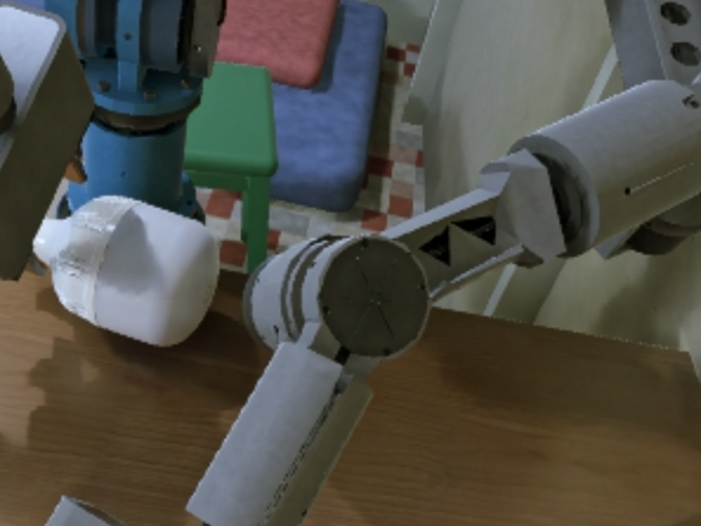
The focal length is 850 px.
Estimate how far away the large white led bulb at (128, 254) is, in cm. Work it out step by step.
True size ~ 9.3 cm
Edge pixels: (103, 327), (146, 203)
Size in the image = sqrt((146 - 103)**2 + (327 - 203)**2) = 131 px
Depth = focal length * true size / size in the image = 850 * 9.3 / 131 = 60.3 cm
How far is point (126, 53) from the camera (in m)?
0.733
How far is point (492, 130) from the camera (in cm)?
156.3
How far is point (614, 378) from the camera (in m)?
0.690
